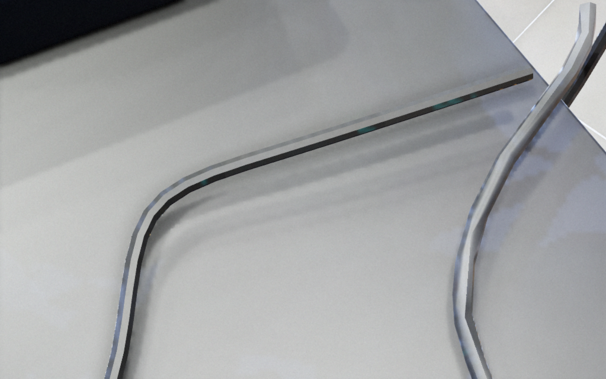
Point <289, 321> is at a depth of 25.8cm.
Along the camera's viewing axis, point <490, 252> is 27.0cm out.
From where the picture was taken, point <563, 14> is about 140.2cm away.
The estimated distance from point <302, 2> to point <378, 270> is 8.6cm.
